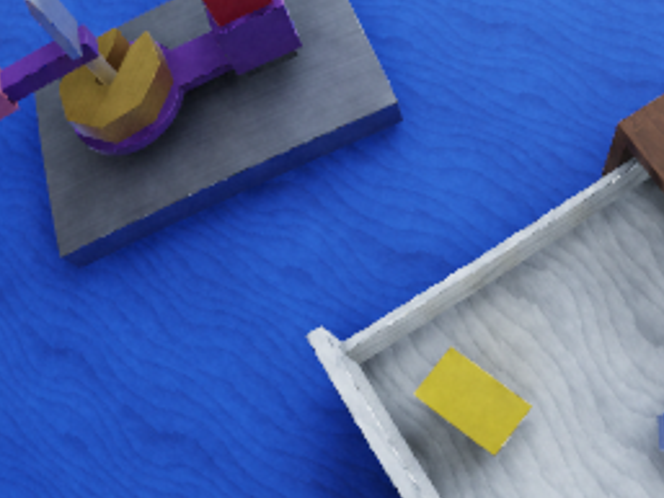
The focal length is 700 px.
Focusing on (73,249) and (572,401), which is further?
(73,249)

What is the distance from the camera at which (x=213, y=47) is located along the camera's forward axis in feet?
0.896

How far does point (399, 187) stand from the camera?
0.886 ft

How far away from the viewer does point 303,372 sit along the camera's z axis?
10.11 inches

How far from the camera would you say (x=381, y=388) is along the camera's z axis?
0.236m

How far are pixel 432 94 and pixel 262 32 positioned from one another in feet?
0.244

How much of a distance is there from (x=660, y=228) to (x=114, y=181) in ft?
0.695

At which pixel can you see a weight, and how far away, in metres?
(81, 107), 0.262 metres

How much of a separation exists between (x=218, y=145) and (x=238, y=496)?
0.440 feet

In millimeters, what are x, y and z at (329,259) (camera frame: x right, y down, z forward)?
(-1, 4, 268)

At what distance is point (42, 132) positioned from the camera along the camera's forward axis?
0.298 m

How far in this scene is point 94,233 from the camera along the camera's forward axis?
0.275 m

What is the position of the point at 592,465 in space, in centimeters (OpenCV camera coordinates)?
(8.3, 7.2, 21.1)

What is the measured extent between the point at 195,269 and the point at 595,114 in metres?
0.171

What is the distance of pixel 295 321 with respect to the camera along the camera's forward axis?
0.263m

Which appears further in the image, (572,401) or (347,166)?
(347,166)

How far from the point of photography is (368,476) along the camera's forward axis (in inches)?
9.45
